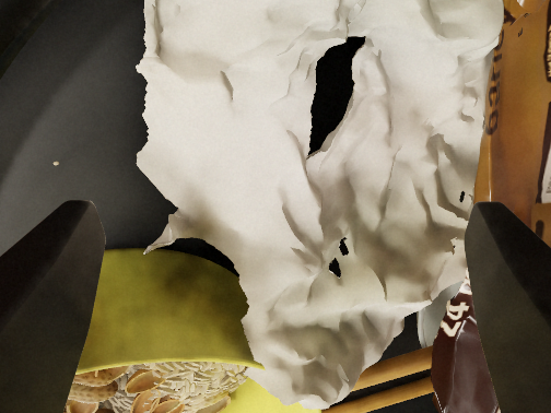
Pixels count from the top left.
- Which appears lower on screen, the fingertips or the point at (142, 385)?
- The point at (142, 385) is lower in the photo.
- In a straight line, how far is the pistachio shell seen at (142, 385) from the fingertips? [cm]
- The pistachio shell seen at (142, 385) is 12.2 cm away.
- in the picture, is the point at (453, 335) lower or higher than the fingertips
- The point at (453, 335) is lower in the picture.
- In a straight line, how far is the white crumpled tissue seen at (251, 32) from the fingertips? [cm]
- The white crumpled tissue seen at (251, 32) is 4.1 cm away.
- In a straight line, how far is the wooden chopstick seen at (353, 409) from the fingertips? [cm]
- The wooden chopstick seen at (353, 409) is 21.5 cm away.
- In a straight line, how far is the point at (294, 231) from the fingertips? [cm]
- The point at (294, 231) is 3.2 cm away.
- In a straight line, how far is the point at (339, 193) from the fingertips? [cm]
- The point at (339, 193) is 3.9 cm away.
